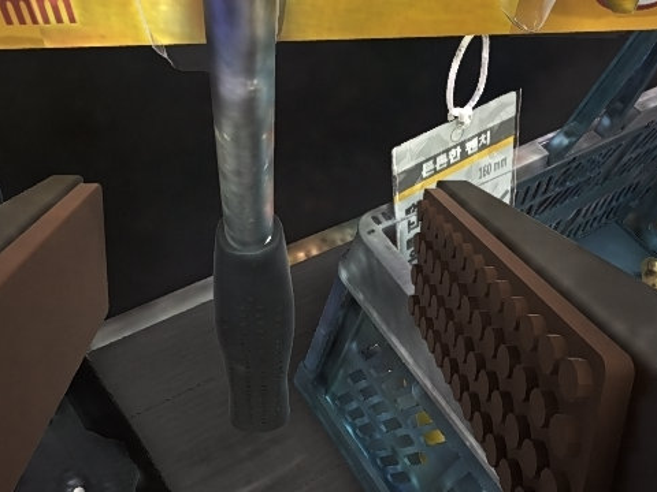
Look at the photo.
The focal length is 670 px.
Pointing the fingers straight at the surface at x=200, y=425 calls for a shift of 3.1 cm to the left and 18.3 cm down.
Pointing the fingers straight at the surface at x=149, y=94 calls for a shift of 4.6 cm to the left and 0.4 cm up.
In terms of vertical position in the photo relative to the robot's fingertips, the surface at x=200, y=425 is further down.
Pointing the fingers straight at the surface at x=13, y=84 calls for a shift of 8.9 cm to the left and 1.2 cm up.
